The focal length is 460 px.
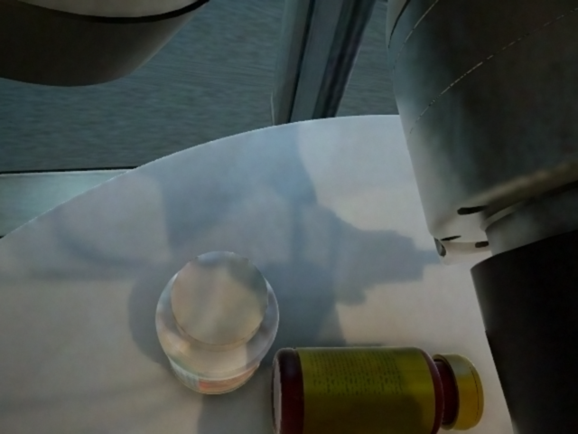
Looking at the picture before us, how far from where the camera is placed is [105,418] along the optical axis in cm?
24.9

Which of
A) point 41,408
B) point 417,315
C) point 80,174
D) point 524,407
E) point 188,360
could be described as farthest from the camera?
point 80,174

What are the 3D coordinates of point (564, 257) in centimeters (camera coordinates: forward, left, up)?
(7.6, -4.5, -0.7)

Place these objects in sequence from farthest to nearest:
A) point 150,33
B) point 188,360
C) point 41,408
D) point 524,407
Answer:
point 41,408 → point 188,360 → point 150,33 → point 524,407

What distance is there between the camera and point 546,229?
0.084 metres

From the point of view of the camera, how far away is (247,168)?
33.3 cm

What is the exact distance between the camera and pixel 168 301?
208 millimetres

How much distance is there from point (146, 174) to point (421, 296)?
0.667 ft

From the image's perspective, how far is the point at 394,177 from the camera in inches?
13.78

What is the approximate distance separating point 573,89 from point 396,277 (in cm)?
25.3

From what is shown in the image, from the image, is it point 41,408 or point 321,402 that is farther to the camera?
point 41,408

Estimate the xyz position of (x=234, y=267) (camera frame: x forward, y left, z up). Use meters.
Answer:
(0.195, 0.023, -0.021)

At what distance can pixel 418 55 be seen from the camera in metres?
0.097

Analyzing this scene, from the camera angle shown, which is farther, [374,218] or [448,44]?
[374,218]

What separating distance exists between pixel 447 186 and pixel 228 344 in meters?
0.120

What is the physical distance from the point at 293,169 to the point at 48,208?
4.273 ft

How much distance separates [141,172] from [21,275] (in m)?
0.097

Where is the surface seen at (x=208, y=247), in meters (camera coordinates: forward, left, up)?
(0.302, 0.053, -0.020)

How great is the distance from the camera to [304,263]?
0.308 metres

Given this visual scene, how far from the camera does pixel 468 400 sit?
240 mm

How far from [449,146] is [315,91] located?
39.05 inches

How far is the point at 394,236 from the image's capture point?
327 mm

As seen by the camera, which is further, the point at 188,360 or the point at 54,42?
the point at 188,360
